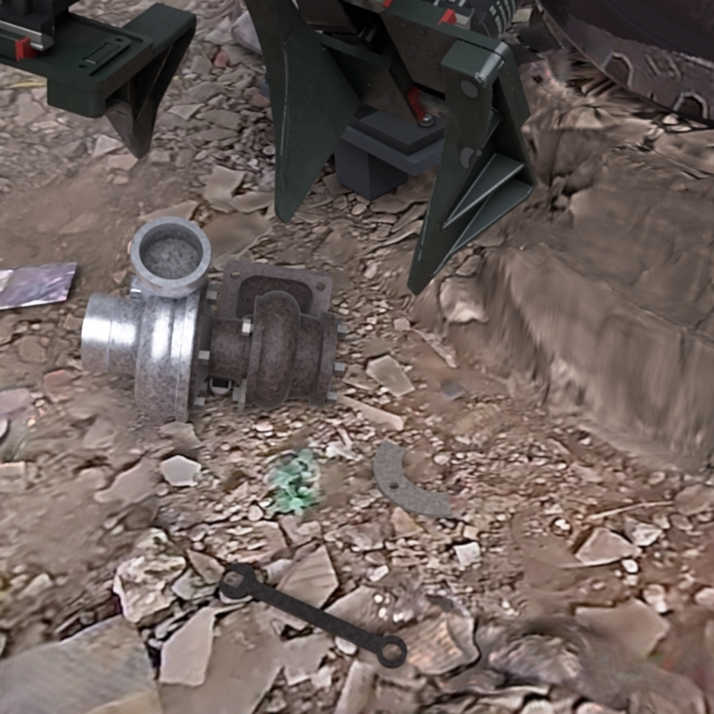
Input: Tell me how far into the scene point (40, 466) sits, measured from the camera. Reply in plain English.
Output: Around 21.8 in.
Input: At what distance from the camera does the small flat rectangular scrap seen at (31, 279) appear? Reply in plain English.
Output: Roughly 28.1 in.
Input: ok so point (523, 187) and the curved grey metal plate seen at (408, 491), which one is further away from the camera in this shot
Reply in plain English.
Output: The more distant is the curved grey metal plate seen at (408, 491).
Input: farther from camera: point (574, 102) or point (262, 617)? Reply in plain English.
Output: Point (574, 102), it's more distant.
